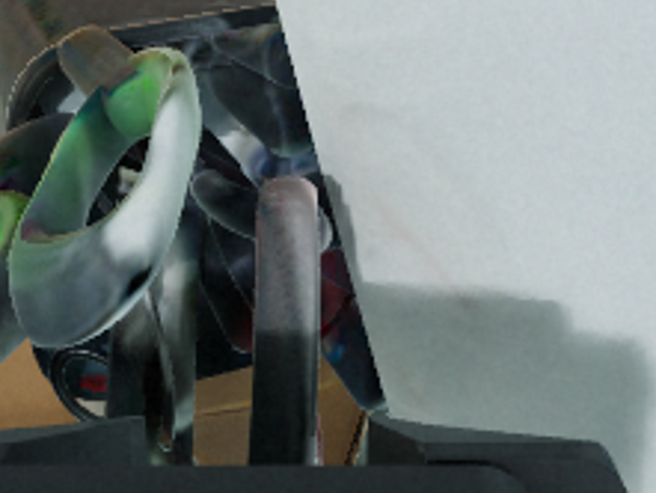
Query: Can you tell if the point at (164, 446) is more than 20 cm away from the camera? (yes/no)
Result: yes
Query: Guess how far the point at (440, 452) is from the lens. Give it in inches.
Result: 5.1
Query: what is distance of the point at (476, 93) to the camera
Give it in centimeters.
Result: 24.0
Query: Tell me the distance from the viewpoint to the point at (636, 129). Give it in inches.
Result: 8.7
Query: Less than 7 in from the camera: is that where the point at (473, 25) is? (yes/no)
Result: no
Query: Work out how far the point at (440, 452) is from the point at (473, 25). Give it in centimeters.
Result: 11.9
